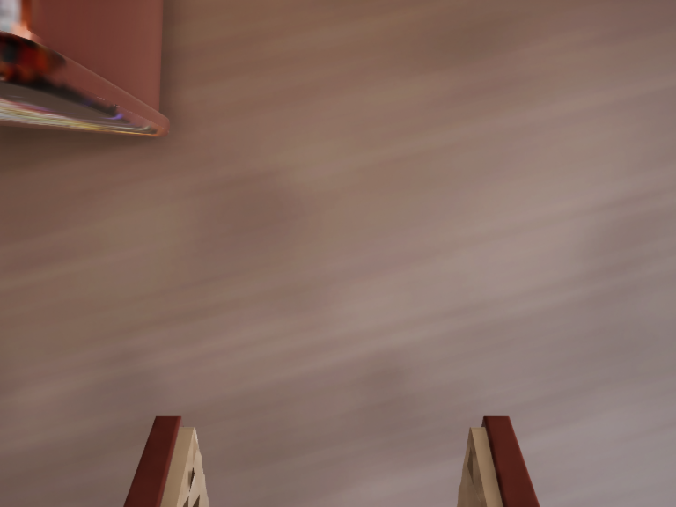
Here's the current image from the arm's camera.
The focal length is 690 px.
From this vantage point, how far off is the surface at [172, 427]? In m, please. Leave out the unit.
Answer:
0.093
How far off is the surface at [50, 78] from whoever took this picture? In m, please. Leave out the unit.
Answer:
0.095
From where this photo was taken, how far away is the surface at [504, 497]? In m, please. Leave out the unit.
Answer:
0.084
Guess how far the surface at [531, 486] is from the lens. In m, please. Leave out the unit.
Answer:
0.086
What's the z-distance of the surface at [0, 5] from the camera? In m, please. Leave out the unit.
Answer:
0.089
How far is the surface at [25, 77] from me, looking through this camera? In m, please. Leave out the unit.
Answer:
0.090
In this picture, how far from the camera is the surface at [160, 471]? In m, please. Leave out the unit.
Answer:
0.088
